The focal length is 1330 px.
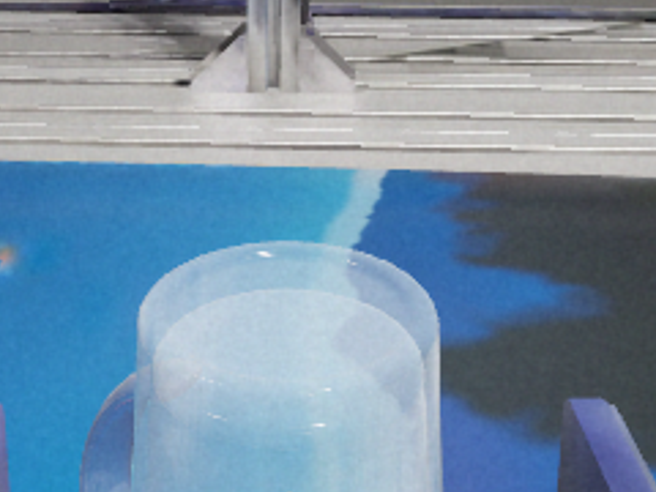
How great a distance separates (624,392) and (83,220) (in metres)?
0.26

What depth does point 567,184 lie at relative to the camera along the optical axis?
671mm

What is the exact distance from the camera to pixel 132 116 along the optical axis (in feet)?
2.44

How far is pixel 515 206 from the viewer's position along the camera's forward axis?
64.8cm

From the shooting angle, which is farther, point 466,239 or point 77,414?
point 466,239

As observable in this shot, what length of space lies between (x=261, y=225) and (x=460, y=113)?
18.6cm

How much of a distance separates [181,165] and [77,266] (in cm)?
12.1

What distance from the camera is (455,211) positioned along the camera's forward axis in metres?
0.64

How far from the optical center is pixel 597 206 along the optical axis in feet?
2.13

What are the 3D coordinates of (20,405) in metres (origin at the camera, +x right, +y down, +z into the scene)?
(-0.113, 0.059, 0.486)

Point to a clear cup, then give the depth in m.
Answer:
[332,370], 0.280 m

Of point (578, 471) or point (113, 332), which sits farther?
point (113, 332)

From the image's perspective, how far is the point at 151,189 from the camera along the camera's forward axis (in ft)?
2.16

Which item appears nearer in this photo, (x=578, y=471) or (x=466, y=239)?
(x=578, y=471)

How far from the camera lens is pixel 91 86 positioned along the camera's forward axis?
0.78 meters

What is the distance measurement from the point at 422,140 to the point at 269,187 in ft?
0.34

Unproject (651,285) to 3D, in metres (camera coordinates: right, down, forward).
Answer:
(0.139, 0.017, 0.575)

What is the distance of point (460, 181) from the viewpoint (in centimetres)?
67.2
